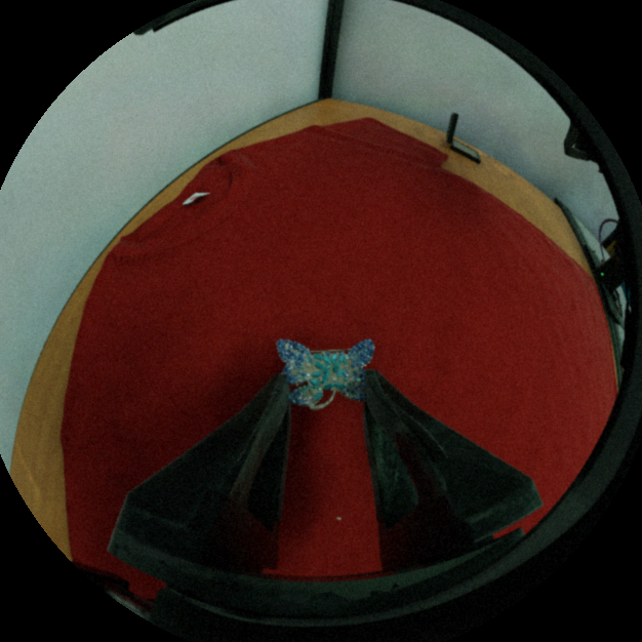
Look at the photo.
larger camera distance point (130, 347) or the brooch at (339, 369): point (130, 347)
the brooch at (339, 369) ↔ point (508, 362) distance: 14.7 centimetres
point (264, 399) ↔ point (449, 287) distance: 16.1 centimetres
depth to point (393, 478): 6.9 centimetres
point (508, 362) z distance from camera: 14.2 centimetres
